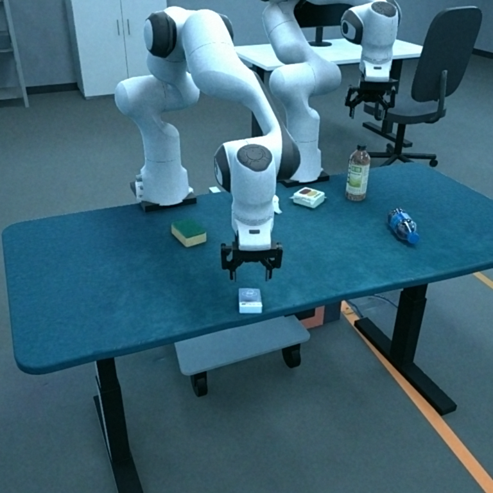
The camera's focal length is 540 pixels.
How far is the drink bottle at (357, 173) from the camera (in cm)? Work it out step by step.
True size ≈ 16.8 cm
Endpoints: (354, 200), (361, 150)
Size in pixels = sqrt((361 - 354)^2 + (200 - 150)^2) = 50 px
Depth = focal length * true size / size in pixels = 540 * 16.8 / 50 = 181.4 cm
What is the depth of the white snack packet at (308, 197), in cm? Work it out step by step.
True size ≈ 9.7 cm
Endpoints: (294, 193), (322, 201)
Size in pixels = sqrt((322 - 294)^2 + (201 - 193)^2) = 29 px
Depth = focal length * true size / size in pixels = 540 * 9.7 / 29 = 180.6 cm
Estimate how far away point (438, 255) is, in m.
1.501
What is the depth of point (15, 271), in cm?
141.0
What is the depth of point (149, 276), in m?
1.397
